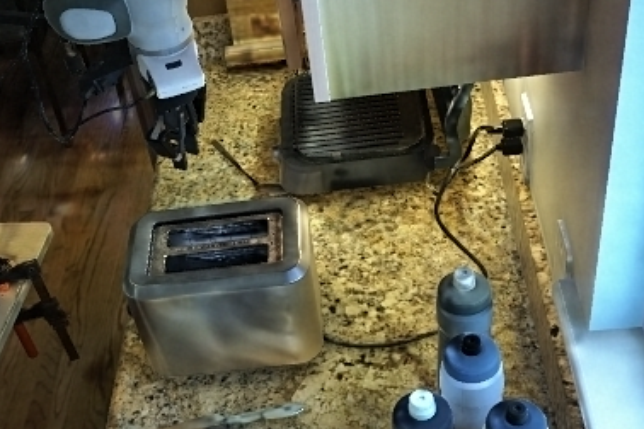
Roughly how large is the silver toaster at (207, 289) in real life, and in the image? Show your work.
Actual span ≈ 26.6 cm
Edge pixels: (126, 299), (318, 277)
Span in the image = sqrt((318 - 126)^2 + (299 - 277)^2) = 193 px
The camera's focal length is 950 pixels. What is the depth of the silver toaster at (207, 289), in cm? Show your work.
Depth = focal length * actual span / span in the image = 950 * 26.6 / 193 = 130.9 cm
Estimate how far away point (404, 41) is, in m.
1.016
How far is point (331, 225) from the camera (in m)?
1.634
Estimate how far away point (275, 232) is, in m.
1.355
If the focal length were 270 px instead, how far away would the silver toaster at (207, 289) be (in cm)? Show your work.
Depth = focal length * actual span / span in the image = 270 * 26.6 / 193 = 37.2 cm
